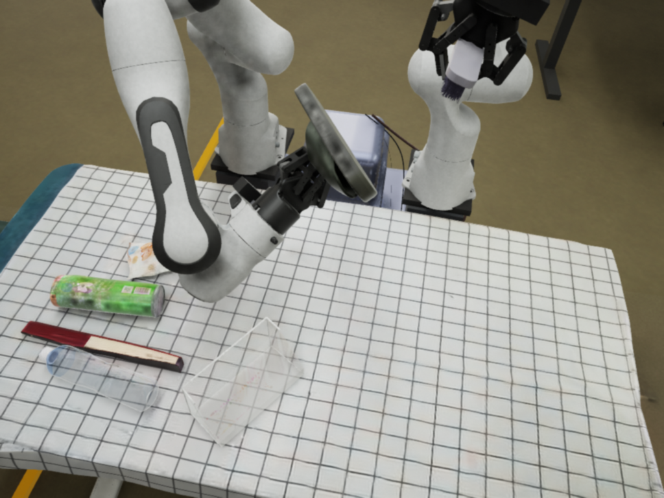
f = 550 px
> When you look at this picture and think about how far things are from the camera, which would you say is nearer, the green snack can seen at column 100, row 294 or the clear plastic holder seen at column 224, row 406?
The clear plastic holder.
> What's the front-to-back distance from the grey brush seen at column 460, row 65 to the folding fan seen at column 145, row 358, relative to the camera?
15.5 in.
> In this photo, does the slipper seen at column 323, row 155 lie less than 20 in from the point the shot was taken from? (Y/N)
N.
